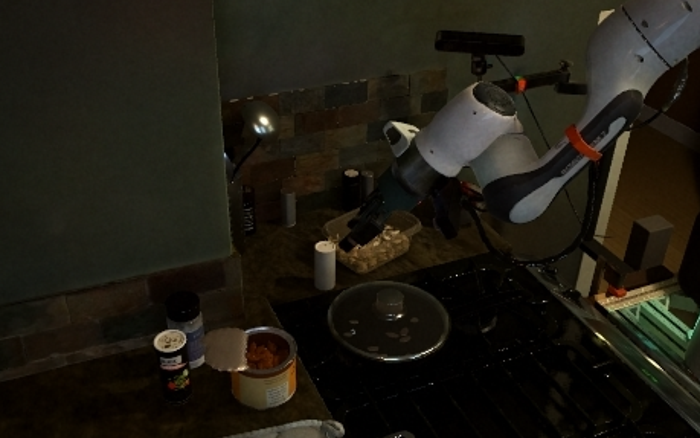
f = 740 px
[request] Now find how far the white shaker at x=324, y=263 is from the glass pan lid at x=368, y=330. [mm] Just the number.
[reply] 259
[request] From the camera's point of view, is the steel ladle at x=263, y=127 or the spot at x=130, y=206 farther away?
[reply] steel ladle at x=263, y=127
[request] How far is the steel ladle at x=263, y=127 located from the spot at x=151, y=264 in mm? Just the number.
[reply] 492
